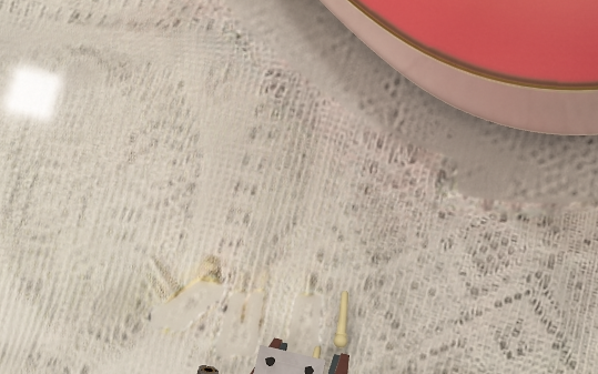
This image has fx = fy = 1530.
Prompt: The spot at [331, 118] is it farther from camera than the spot at [573, 79]?
1. No
2. Yes
Response: 2. Yes

Prompt: Given 40 cm, is the spot at [367, 10] nearer the camera than that?
1. No
2. Yes
Response: 1. No

Prompt: For this image, determine the depth of the spot at [587, 300].
1. 821.5 cm
2. 79.6 cm
3. 173.3 cm
4. 377.3 cm
Response: 2. 79.6 cm

Prompt: If I'm looking through this camera, how far away is the spot at [152, 154]?
1. 10.8 cm
2. 41.9 cm
3. 82.5 cm
4. 21.2 cm
Response: 3. 82.5 cm

Prompt: Check whether the distance from the camera to the spot at [113, 150] is below 180 cm.
1. Yes
2. No
Response: 1. Yes

Prompt: Depth estimate for the spot at [78, 62], please.
1. 84.1 cm
2. 51.9 cm
3. 136.3 cm
4. 32.1 cm
Response: 1. 84.1 cm

